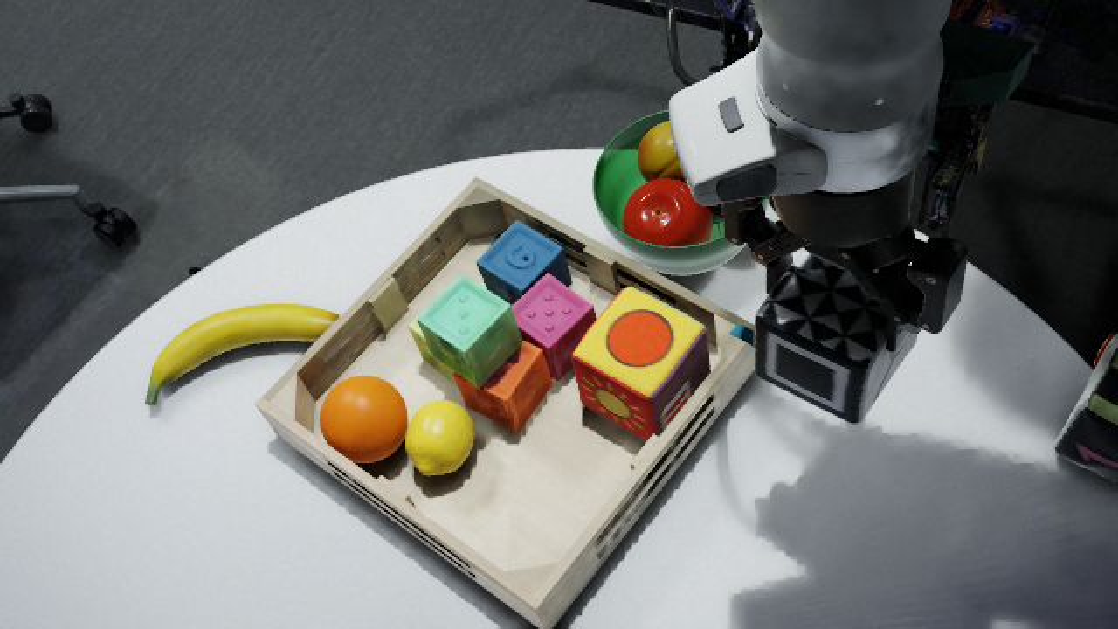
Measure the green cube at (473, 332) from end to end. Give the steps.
Physical size: about 7.5 cm
Edges: (438, 297), (504, 363)
Size in the image = sqrt((504 - 438)^2 + (363 - 297)^2) = 93 px
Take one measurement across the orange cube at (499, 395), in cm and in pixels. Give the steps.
Physical size: about 7.2 cm
Edges: (471, 408), (549, 373)
Size in the image = sqrt((549 - 471)^2 + (408 - 373)^2) = 85 px
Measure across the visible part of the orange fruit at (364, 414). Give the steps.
Physical size: about 6.8 cm
Edges: (364, 376), (364, 463)
Size in the image = 463 - 376 = 87 px
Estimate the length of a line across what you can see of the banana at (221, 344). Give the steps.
Physical size: about 15.1 cm
Edges: (152, 372), (314, 307)
Size in the image = sqrt((314 - 152)^2 + (372 - 307)^2) = 175 px
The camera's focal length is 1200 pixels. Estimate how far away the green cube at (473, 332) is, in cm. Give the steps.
Distance from the camera = focal length * physical size / size in the image = 1200 * 7.5 / 93 = 96.8 cm
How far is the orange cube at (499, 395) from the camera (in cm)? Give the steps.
Distance from the camera = focal length * physical size / size in the image = 1200 * 7.2 / 85 = 101.6 cm
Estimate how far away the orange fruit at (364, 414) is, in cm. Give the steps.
Distance from the camera = focal length * physical size / size in the image = 1200 * 6.8 / 87 = 93.8 cm
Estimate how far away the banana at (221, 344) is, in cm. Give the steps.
Distance from the camera = focal length * physical size / size in the image = 1200 * 15.1 / 175 = 103.5 cm
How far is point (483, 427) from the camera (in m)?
0.98
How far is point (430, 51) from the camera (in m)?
2.35
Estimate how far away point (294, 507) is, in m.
0.97
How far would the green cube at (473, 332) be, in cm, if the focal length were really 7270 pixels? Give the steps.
Distance from the camera = focal length * physical size / size in the image = 7270 * 7.5 / 93 = 586.3 cm
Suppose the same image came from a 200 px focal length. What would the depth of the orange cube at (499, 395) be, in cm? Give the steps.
Distance from the camera = focal length * physical size / size in the image = 200 * 7.2 / 85 = 16.9 cm
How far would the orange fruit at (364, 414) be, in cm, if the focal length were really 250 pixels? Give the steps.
Distance from the camera = focal length * physical size / size in the image = 250 * 6.8 / 87 = 19.5 cm
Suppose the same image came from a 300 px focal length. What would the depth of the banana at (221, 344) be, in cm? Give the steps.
Distance from the camera = focal length * physical size / size in the image = 300 * 15.1 / 175 = 25.9 cm
